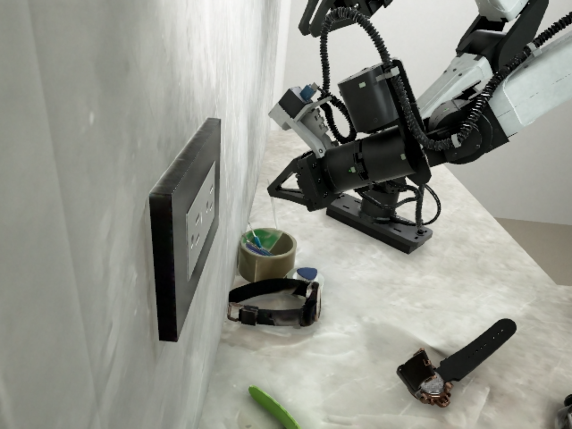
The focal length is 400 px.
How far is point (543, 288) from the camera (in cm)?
63.1
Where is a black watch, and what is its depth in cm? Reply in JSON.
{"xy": [259, 289], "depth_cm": 53.5}
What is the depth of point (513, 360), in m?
0.484
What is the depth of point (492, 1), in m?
0.614
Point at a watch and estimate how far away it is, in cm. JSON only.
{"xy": [422, 369], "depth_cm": 37.3}
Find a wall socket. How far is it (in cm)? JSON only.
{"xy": [177, 264], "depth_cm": 18.3}
